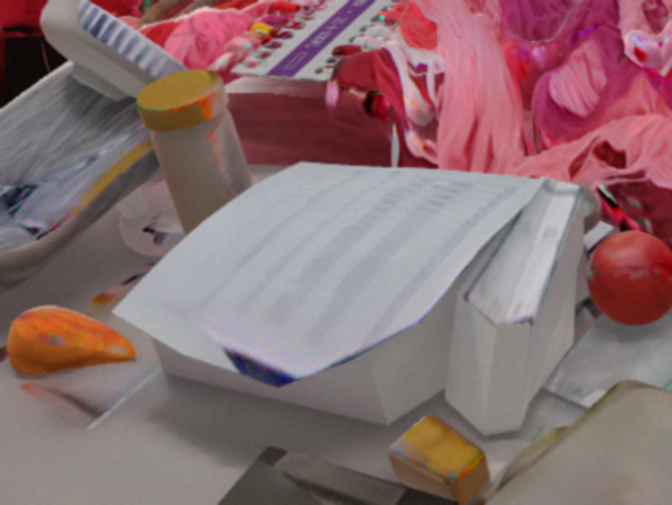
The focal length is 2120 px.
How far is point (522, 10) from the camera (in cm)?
137.0
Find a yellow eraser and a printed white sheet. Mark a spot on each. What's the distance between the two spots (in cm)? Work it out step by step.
Yellow eraser: pixel (429, 466), depth ≈ 107.7 cm
Printed white sheet: pixel (339, 295), depth ≈ 115.3 cm
Difference across the image ≈ 9.8 cm
Depth difference = 115.3 - 107.7 = 7.6 cm
Straight-line distance = √(difference across the image² + depth difference²) = √(9.8² + 7.6²) = 12.4 cm
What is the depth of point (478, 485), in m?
1.078
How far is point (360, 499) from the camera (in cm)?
105.9
